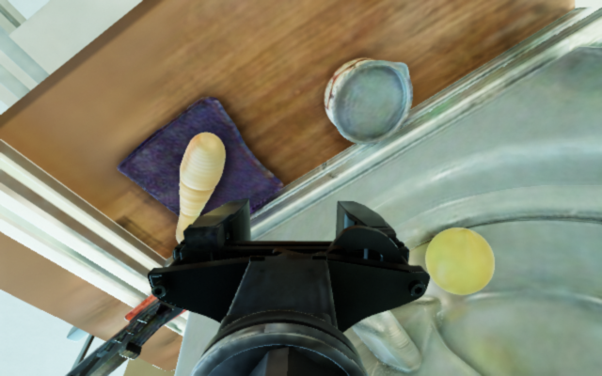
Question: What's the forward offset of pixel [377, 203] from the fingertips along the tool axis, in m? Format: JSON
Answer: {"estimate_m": 0.045}

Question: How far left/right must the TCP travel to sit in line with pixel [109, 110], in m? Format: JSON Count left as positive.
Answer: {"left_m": 0.150}

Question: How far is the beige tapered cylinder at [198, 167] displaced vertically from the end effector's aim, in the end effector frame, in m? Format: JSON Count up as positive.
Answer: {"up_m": 0.024}

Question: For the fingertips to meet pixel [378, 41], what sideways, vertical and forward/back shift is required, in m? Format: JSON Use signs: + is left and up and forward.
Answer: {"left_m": -0.068, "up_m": 0.122, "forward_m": 0.094}

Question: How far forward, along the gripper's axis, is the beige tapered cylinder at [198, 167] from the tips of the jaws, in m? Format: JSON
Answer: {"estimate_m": 0.053}

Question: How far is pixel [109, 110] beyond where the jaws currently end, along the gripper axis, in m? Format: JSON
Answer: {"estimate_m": 0.076}

